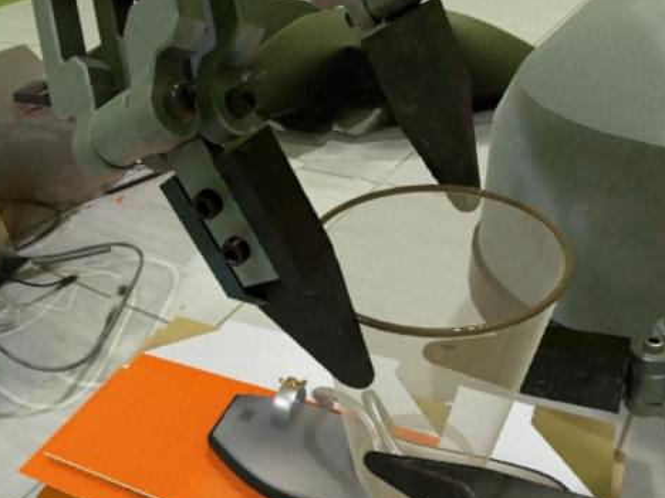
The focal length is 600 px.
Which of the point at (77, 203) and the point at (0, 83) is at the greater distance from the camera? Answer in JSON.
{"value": "point at (0, 83)"}
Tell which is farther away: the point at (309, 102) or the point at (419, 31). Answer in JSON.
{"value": "point at (309, 102)"}
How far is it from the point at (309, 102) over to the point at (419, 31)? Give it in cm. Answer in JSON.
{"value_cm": 84.2}
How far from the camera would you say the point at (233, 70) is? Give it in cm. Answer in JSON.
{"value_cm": 10.3}
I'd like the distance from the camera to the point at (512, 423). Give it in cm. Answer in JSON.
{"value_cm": 43.8}
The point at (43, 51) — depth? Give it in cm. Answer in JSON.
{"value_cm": 10.7}
